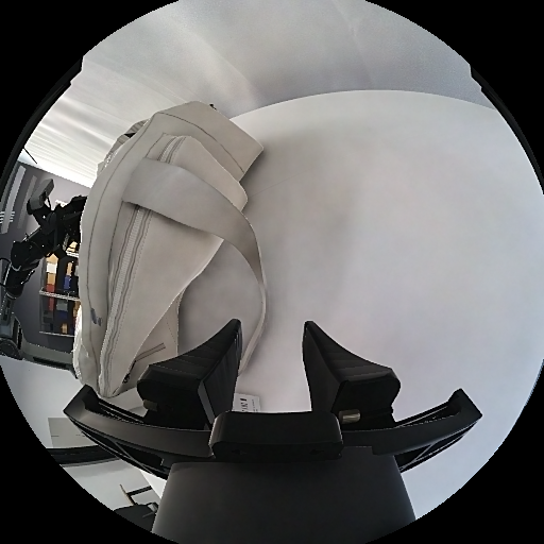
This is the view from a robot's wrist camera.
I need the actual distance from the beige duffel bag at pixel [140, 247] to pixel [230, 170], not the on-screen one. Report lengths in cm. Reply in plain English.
Around 17.7 cm, point to point.
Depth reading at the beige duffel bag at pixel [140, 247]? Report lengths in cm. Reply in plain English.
Depth: 12.3 cm.
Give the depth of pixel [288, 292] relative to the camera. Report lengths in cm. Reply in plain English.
Roughly 21.2 cm from the viewpoint.
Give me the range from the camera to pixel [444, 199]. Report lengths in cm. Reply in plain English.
About 13.5 cm from the camera.
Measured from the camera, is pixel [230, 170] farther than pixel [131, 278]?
yes
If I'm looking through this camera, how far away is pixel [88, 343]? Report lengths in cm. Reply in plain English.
11.9 cm from the camera.
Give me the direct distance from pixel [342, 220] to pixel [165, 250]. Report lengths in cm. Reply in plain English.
They're about 17.2 cm apart.
